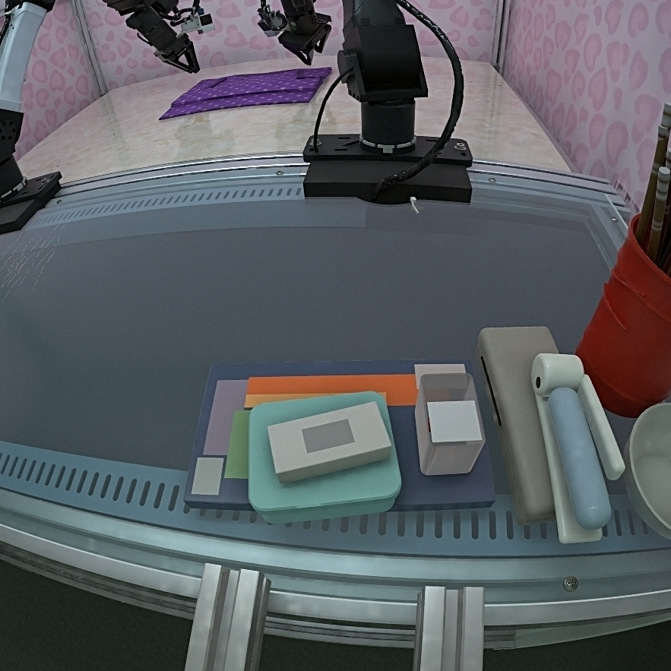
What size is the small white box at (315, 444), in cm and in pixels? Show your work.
Actual size ≈ 5.8 cm
Opposite edges: (272, 455), (385, 429)
Apparent size = sqrt((385 - 272)^2 + (455 - 429)^2) = 116 px
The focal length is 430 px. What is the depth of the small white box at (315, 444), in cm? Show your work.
Depth = focal length * actual size / apparent size = 430 * 5.8 / 116 = 21.5 cm
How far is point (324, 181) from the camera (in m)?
0.424
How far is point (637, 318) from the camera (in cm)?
20.8
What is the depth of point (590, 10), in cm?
42.5
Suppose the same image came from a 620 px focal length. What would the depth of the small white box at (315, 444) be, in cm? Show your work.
Depth = focal length * actual size / apparent size = 620 * 5.8 / 116 = 31.0 cm
